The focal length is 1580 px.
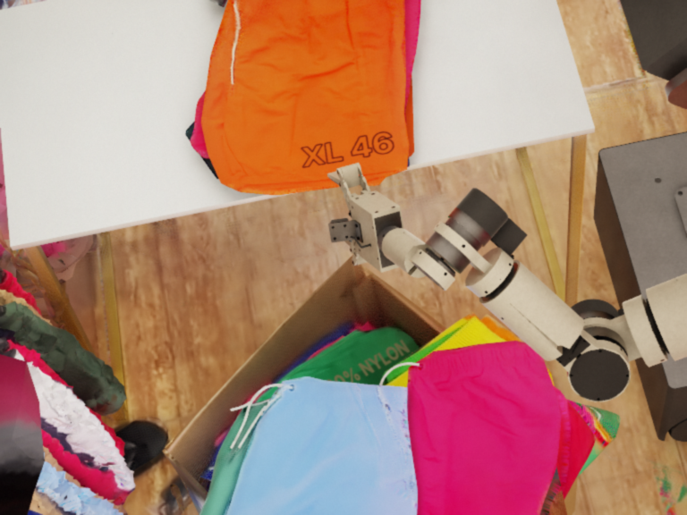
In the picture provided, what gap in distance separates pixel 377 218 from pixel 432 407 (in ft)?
1.71

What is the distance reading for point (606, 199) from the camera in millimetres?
2918

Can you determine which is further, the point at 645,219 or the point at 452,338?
the point at 645,219

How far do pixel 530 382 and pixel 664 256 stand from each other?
498mm

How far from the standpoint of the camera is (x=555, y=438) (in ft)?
7.84

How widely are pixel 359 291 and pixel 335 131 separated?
0.53 metres

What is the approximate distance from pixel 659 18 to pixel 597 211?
1.08 meters

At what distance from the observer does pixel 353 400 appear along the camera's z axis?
2433 mm

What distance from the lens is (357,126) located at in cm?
239.0

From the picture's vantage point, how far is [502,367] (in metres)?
2.45

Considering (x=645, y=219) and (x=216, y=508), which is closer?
(x=216, y=508)

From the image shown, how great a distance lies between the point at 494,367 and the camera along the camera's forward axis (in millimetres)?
2452

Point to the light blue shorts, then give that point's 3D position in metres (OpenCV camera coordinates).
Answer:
(345, 451), at (0.003, 0.294, 2.395)

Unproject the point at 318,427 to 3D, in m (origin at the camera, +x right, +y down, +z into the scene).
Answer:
(-0.039, 0.262, 2.418)

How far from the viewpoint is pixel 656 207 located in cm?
284.5

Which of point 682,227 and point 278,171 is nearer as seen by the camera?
point 278,171

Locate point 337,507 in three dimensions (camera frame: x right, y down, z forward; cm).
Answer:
(-0.9, 37.4, 235.5)

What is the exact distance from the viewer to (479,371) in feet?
8.04
